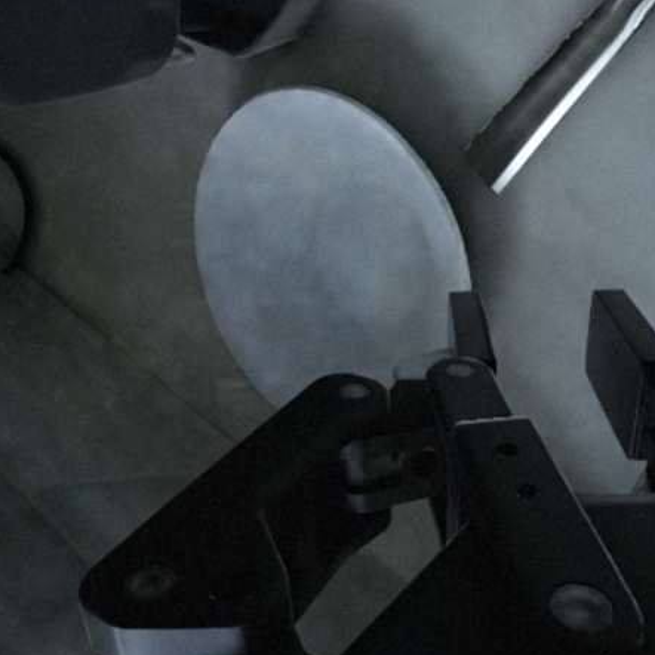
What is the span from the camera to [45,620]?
0.341 m

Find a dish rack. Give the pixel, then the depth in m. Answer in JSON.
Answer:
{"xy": [31, 15], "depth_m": 0.184}

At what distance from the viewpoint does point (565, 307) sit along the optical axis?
243 millimetres

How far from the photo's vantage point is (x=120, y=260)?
1.410 ft

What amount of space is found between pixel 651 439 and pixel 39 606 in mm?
314

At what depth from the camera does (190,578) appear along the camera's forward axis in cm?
8.3

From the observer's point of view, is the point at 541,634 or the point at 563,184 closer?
the point at 541,634

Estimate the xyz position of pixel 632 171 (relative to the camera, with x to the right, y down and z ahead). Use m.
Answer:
(0.092, -0.047, 0.214)

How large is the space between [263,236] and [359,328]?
5.8cm

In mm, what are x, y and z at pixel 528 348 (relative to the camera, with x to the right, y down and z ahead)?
(73, 8, 259)

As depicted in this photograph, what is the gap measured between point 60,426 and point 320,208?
217mm

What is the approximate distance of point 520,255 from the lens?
0.817ft

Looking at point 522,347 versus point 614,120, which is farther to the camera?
point 522,347

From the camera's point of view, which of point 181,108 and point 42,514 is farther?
point 42,514

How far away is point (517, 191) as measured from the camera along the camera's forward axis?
0.794ft

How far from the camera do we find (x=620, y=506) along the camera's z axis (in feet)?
0.304

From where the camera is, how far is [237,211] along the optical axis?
1.015ft

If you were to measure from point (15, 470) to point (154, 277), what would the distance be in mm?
127
